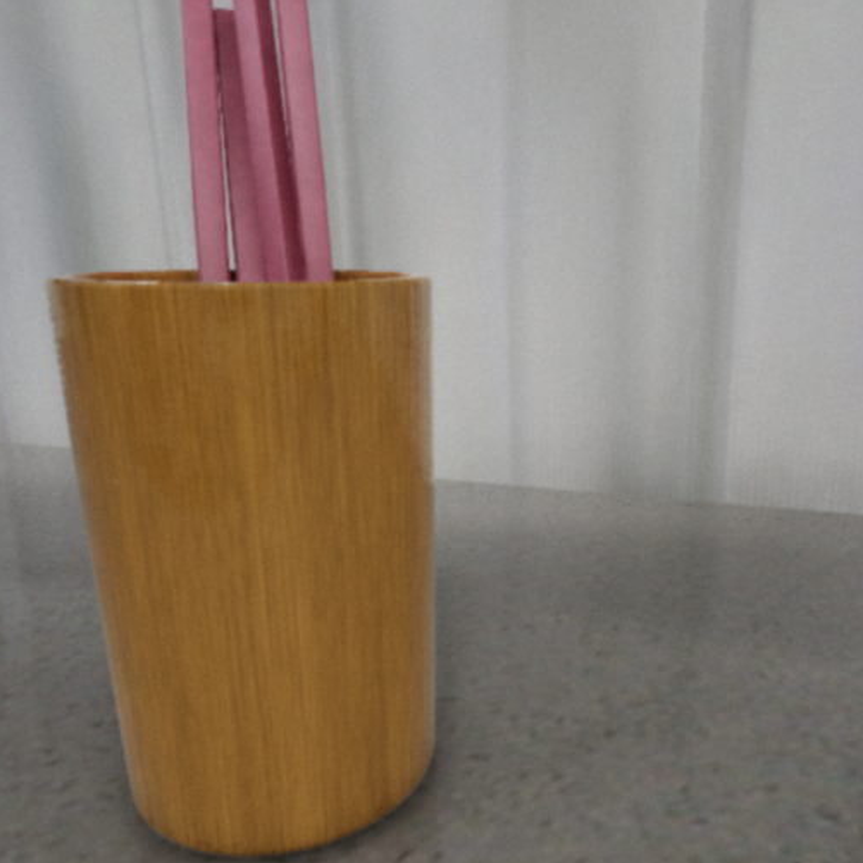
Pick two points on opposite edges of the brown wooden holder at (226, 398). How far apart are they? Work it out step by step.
True size: about 7.4 cm
Opposite edges: (91, 565), (433, 560)
Apparent size = sqrt((433 - 91)^2 + (565 - 560)^2) = 342 px
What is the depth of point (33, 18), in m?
0.52
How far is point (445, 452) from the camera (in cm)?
51.1
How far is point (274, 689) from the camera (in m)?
0.17
